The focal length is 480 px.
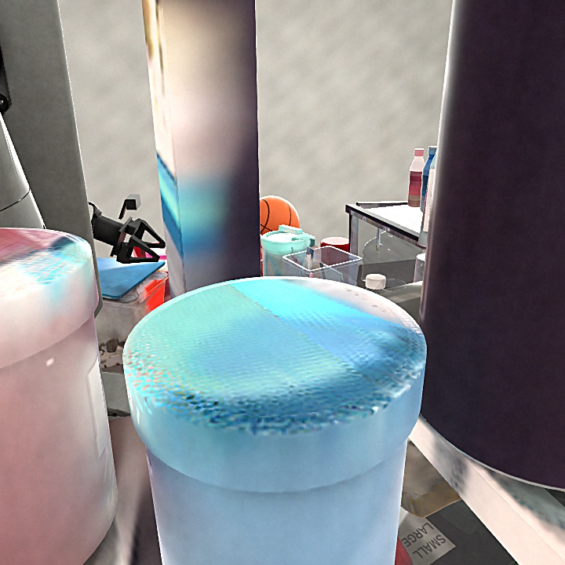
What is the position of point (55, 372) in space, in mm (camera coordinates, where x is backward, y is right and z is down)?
(-164, -78, 31)

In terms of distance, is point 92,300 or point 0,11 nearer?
point 92,300

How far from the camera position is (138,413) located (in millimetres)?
120

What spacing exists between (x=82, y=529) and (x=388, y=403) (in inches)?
5.87

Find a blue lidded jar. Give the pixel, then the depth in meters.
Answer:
(312, 445), 0.104 meters

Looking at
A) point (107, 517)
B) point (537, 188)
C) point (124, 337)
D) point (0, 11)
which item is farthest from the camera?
point (124, 337)

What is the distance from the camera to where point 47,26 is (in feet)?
1.59

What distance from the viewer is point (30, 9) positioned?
1.561ft

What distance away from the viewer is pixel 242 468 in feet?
0.35

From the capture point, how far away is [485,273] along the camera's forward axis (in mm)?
152

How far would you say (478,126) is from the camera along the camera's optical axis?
0.14m

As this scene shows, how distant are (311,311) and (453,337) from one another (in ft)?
0.18

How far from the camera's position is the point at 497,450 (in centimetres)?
16.7

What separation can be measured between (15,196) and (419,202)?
1008 millimetres

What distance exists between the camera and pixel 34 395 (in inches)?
6.21

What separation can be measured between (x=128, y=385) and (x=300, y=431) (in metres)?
0.05

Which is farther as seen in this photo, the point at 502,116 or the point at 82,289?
the point at 82,289

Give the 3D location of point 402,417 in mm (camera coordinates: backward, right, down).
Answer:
(-117, 29, 33)
